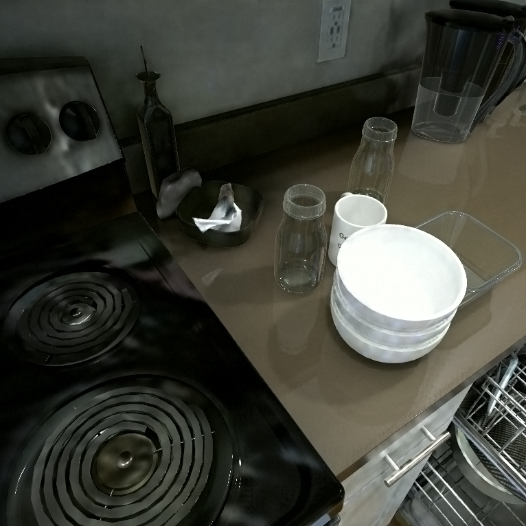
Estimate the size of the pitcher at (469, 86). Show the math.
True span ~ 24.0 cm
Endpoints: (463, 140), (476, 32)
Span in the image = sqrt((476 - 463)**2 + (140 - 32)**2) = 109 px
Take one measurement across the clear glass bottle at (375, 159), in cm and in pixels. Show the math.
True span ~ 6.9 cm
Endpoints: (355, 154), (394, 164)
Span in the image = sqrt((394 - 355)**2 + (164 - 154)**2) = 40 px
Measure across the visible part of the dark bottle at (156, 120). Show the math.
True span ~ 5.6 cm
Endpoints: (138, 124), (172, 118)
Span in the image = sqrt((172 - 138)**2 + (124 - 118)**2) = 35 px
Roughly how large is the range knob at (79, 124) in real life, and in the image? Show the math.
True span ~ 5.6 cm
Endpoints: (79, 101), (79, 141)
Span in the image = 141 - 101 = 40 px
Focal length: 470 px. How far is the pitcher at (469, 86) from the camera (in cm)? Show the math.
Distance = focal length * true span / span in the image = 470 * 24.0 / 109 = 103.5 cm
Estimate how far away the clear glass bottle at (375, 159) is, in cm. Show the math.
Distance = focal length * true span / span in the image = 470 * 6.9 / 40 = 81.1 cm
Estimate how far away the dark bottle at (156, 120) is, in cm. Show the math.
Distance = focal length * true span / span in the image = 470 * 5.6 / 35 = 75.2 cm
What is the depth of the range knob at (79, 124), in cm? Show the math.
Distance = focal length * true span / span in the image = 470 * 5.6 / 40 = 65.8 cm
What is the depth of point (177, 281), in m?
0.71
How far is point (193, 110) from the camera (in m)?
0.86
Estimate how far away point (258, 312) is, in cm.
69.0
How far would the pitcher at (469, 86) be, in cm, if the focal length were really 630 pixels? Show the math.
Distance = focal length * true span / span in the image = 630 * 24.0 / 109 = 138.7 cm
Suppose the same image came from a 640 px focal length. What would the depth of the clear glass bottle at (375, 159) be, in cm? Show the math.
Distance = focal length * true span / span in the image = 640 * 6.9 / 40 = 110.4 cm
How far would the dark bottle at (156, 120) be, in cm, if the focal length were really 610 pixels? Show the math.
Distance = focal length * true span / span in the image = 610 * 5.6 / 35 = 97.6 cm
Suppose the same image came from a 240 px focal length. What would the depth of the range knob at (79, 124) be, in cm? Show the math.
Distance = focal length * true span / span in the image = 240 * 5.6 / 40 = 33.6 cm
